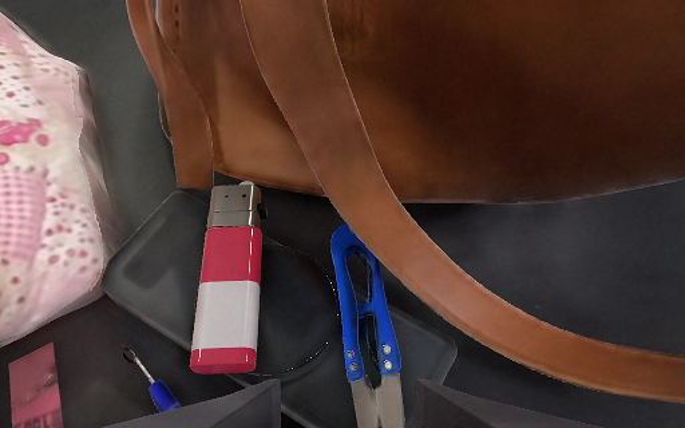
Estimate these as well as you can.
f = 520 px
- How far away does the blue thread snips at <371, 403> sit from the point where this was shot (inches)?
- 7.2 in.
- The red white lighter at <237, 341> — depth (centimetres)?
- 18.6 cm.
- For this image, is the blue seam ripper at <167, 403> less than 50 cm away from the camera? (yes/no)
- Yes.
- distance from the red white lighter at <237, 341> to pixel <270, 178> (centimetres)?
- 10.3 cm.
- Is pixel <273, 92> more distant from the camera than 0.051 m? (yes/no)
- Yes.
